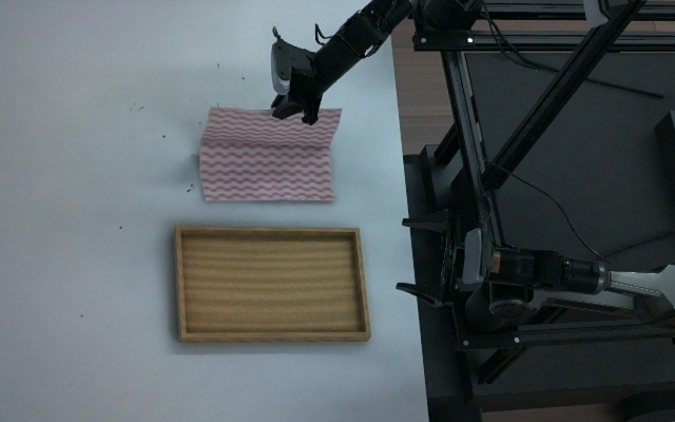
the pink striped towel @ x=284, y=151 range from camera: 2.51 meters
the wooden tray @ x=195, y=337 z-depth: 2.31 meters
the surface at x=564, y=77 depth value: 2.28 meters
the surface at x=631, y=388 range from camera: 3.10 meters
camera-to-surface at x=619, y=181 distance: 2.70 meters
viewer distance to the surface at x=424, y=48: 2.72 meters
